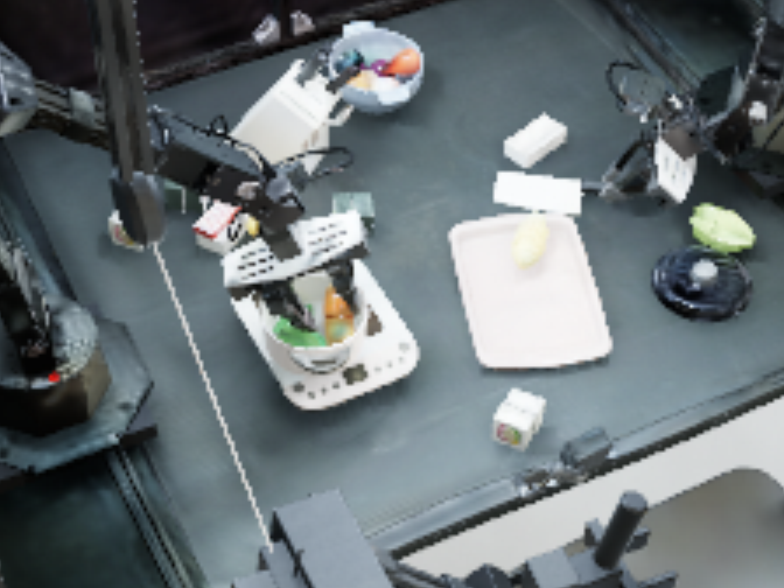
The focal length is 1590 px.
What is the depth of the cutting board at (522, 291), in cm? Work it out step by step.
Real size ≈ 15.3 cm
Endpoints: (465, 305), (590, 276)
Size in pixels = sqrt((590 - 465)^2 + (305 - 276)^2) = 128 px
Distance from the camera = focal length * real size / size in pixels = 1590 * 15.3 / 128 = 190.1 cm
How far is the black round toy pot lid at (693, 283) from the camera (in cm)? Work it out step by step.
Real size ≈ 11.4 cm
Endpoints: (651, 283), (751, 283)
Size in pixels = 751 - 651 = 100 px
Distance from the camera = focal length * real size / size in pixels = 1590 * 11.4 / 100 = 181.3 cm
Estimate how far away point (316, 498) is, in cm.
113.9
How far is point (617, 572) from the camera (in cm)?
133.5
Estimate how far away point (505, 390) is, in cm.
171.7
